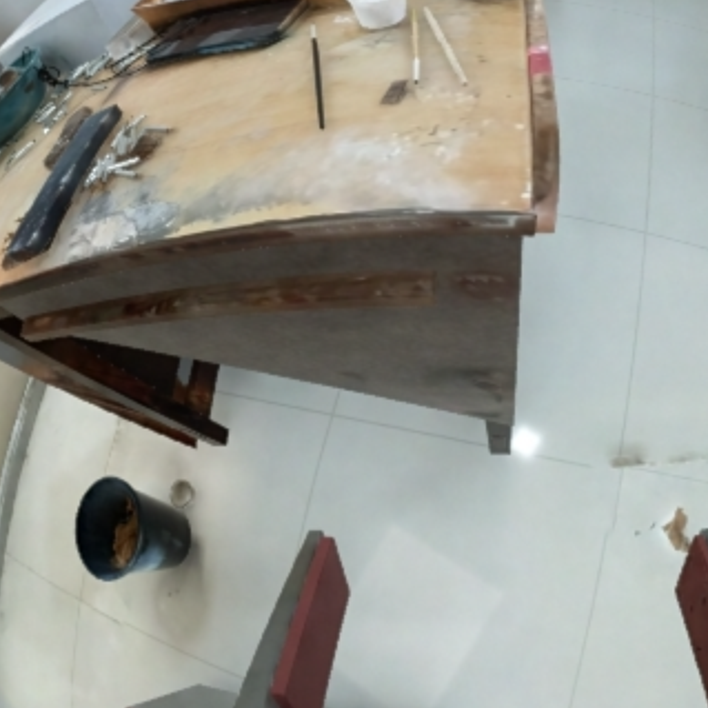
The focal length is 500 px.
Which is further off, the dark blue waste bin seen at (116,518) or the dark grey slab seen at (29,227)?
The dark blue waste bin
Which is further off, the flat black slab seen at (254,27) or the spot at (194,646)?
The spot at (194,646)
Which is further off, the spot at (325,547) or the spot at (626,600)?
The spot at (626,600)
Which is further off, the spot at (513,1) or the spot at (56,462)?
The spot at (56,462)
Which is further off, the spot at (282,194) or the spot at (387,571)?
The spot at (387,571)
